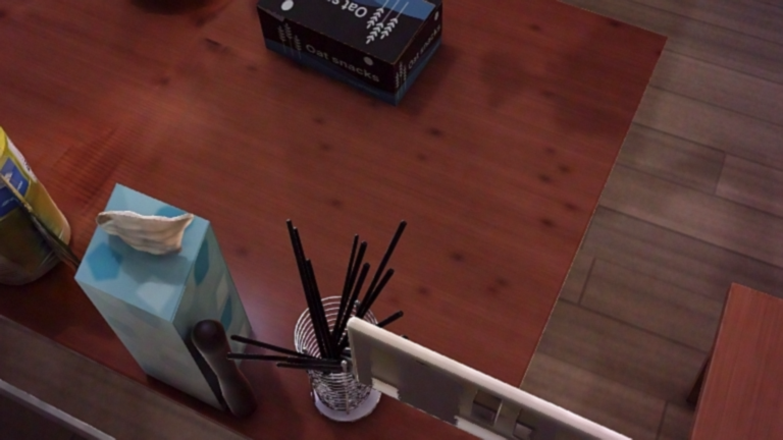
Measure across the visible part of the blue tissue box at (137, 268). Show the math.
Actual span ≈ 15.8 cm
Opposite edges: (87, 248), (225, 305)
Span in the image = √((225 − 87)² + (305 − 248)²) = 149 px
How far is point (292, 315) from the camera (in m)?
1.059
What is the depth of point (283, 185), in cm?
115.5
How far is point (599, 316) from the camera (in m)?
1.855
